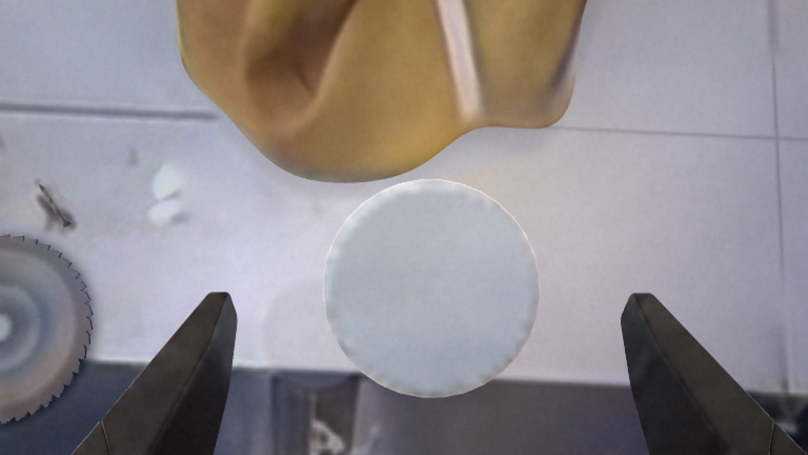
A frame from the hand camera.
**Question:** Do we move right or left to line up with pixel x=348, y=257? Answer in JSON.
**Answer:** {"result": "left"}

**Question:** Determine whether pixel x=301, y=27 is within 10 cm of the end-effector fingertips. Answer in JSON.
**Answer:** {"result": false}

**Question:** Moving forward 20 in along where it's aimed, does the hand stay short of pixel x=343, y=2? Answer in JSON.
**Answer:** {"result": false}

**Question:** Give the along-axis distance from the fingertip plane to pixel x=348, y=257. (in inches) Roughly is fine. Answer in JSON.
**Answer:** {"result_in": 1}

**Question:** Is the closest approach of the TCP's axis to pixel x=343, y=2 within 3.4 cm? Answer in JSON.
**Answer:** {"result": false}

